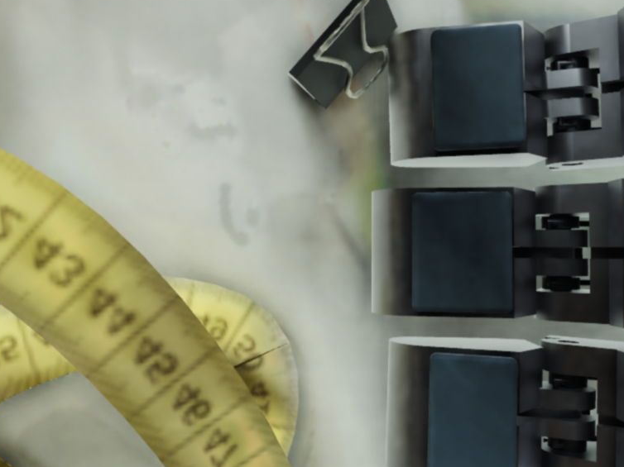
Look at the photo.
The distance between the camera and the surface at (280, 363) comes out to 0.12 metres.
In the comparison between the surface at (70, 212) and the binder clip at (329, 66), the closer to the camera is the surface at (70, 212).
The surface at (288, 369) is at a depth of 0.12 metres.
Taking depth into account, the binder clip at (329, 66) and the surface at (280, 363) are 0.06 metres apart.
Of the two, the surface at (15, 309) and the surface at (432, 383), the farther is the surface at (432, 383).
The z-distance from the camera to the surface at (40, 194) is 0.08 metres.
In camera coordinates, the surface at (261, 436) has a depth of 0.10 metres.
